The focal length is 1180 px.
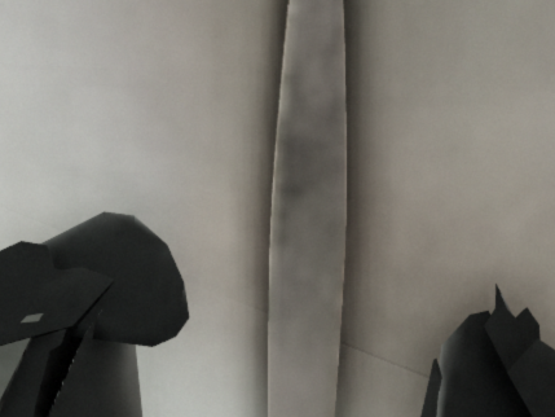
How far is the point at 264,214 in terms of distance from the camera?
5.74 inches

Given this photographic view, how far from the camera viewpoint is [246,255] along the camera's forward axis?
14.8 cm

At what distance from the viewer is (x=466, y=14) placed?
13.6 cm

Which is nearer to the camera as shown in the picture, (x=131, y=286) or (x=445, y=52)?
(x=131, y=286)

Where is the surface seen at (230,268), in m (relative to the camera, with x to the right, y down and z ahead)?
(-0.006, 0.008, 0.149)

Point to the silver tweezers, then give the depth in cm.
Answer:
(313,74), 13.0 cm

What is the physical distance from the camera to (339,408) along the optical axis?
15.6 centimetres

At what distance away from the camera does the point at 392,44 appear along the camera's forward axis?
0.138 meters

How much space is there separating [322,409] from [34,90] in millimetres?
54

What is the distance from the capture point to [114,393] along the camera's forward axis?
101mm

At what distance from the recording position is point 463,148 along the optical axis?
0.467 ft

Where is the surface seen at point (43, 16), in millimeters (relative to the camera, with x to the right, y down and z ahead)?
(-27, -22, 137)

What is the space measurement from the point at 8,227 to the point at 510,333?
0.064 meters

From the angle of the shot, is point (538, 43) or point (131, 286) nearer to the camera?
point (131, 286)

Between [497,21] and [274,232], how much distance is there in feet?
0.117

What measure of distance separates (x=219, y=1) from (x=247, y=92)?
11 millimetres

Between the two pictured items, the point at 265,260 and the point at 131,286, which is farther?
the point at 265,260

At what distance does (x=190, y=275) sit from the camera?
0.149 m
